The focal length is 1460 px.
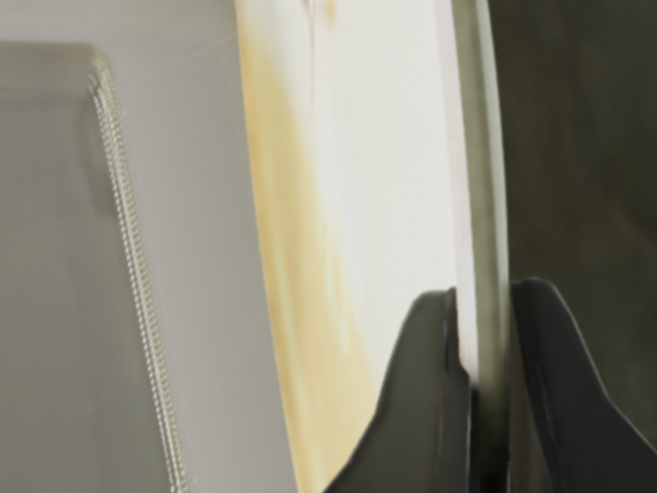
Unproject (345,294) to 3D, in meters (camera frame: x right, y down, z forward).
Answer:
(0.003, 0.009, 0.272)

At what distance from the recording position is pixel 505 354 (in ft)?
0.467

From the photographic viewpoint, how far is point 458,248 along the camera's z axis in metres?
0.137

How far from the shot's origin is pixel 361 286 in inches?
9.93

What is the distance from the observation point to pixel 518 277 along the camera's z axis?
8.91 inches

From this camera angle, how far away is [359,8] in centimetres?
22.6

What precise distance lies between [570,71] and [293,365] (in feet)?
0.457

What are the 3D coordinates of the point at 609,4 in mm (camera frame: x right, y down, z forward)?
(34, -30, 178)

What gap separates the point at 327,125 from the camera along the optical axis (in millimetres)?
272

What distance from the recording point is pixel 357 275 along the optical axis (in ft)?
0.838

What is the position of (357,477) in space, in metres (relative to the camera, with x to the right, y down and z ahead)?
(0.003, 0.020, 0.126)

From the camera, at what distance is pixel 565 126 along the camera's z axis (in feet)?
0.648

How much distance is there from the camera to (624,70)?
6.98 inches
